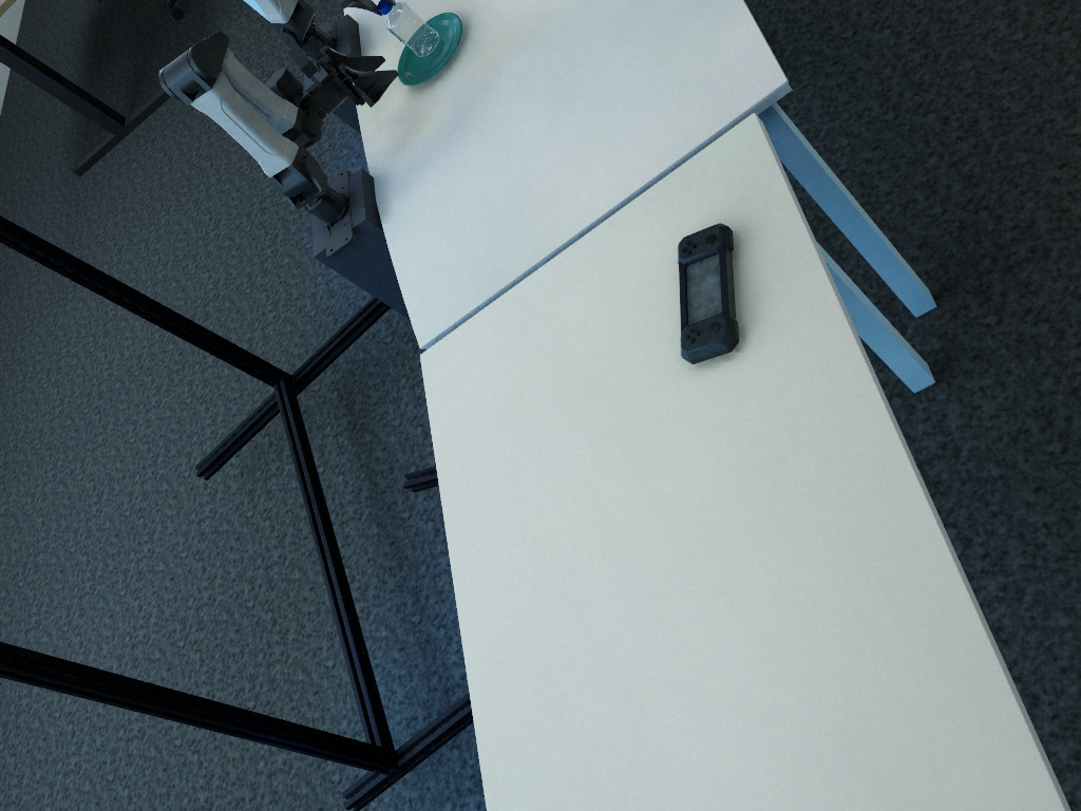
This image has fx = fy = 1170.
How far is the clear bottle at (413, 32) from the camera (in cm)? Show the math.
Real size: about 11.3 cm
Opposite edges: (390, 10), (432, 50)
Size in the image = sqrt((432 - 390)^2 + (50 - 10)^2) = 58 px
Distance from the camera = focal length * real size / size in the image = 1170 * 11.3 / 58 = 227.9 cm
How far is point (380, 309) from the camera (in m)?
3.214
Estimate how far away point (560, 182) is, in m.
1.941
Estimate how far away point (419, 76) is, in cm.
233.1
